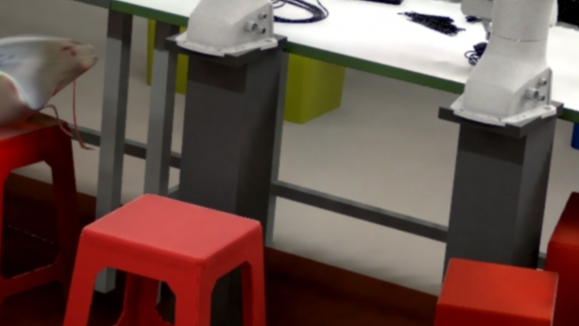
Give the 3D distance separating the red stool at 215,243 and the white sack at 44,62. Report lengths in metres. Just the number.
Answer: 0.73
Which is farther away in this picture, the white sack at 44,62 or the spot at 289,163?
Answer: spot at 289,163
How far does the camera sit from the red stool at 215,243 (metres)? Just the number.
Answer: 4.45
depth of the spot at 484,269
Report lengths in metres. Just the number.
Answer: 4.28
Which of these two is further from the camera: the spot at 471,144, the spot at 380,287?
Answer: spot at 380,287
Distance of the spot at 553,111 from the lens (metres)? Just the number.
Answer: 4.41
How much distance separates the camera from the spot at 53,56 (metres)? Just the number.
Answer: 4.95
